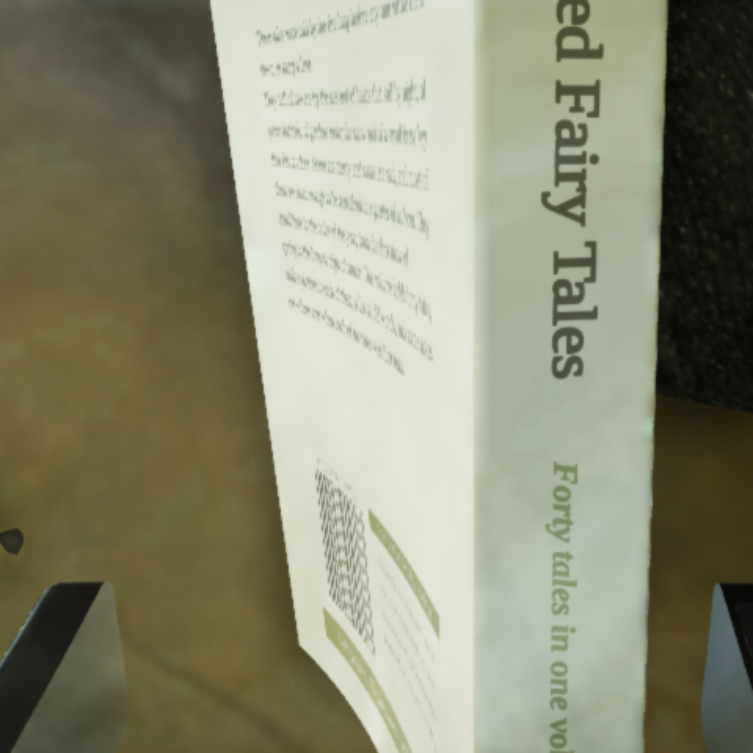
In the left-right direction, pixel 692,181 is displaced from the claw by 1.8 in to the right.
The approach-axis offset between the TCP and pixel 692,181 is 3.0 in.
